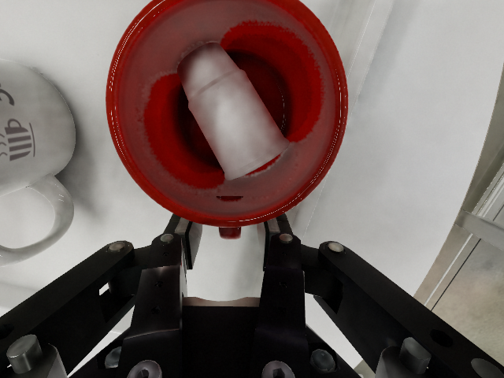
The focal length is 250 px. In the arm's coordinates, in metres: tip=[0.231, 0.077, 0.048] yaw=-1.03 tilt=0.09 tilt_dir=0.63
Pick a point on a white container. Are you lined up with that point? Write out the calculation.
White container: at (213, 103)
Spot straight below the gripper: (231, 200)
Error right in the image ≈ -0.008 m
Error up in the image ≈ 0.062 m
Image right, in the arm's axes = (cos(yaw), sin(yaw)) = (cos(-1.03), sin(-1.03)) = (0.515, -0.857)
Image up, in the arm's axes = (-sin(yaw), cos(yaw)) = (0.857, 0.515)
Move = error right * image right + error up * image up = -0.008 * (0.515, -0.857) + 0.062 * (0.857, 0.515) = (0.049, 0.039) m
Target = tip + move = (0.231, 0.077) + (0.049, 0.039) = (0.280, 0.116) m
Distance to move = sqrt(0.049^2 + 0.039^2) = 0.063 m
Lined up (within 0.02 m)? 0.063 >= 0.02, so no
